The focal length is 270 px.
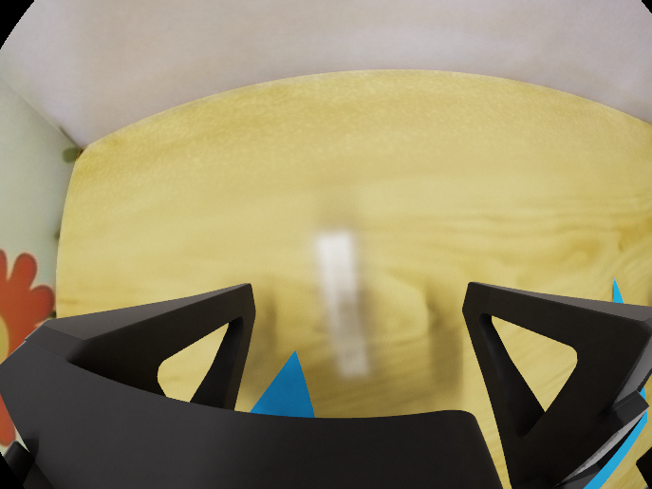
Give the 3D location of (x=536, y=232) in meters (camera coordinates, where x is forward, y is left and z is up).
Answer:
(0.155, -0.153, 0.010)

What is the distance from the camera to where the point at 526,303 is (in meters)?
0.060

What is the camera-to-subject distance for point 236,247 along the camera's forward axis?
160mm

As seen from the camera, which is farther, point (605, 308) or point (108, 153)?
point (108, 153)

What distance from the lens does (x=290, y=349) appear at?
0.475 ft

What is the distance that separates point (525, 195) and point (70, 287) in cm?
37.7

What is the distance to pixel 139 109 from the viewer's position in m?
0.182

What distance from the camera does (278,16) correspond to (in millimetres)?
136

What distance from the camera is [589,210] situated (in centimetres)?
15.8

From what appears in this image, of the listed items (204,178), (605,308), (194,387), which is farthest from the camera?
(204,178)

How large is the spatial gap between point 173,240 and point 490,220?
21.4 centimetres

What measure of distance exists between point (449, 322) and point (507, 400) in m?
0.084

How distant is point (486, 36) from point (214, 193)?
9.83 inches

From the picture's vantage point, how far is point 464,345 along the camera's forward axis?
0.141 m

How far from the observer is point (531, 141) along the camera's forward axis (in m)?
0.174

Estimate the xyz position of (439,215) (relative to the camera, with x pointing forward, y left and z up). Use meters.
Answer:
(0.161, -0.072, 0.019)

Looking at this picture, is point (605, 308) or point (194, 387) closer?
point (605, 308)

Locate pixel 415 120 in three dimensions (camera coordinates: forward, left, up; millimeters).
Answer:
(179, -65, 93)

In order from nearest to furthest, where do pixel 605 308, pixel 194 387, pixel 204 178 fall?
pixel 605 308, pixel 194 387, pixel 204 178

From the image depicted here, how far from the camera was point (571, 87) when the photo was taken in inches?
7.29

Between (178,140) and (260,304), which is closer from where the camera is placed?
(260,304)

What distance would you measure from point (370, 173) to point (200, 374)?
167 millimetres

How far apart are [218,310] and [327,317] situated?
0.282ft
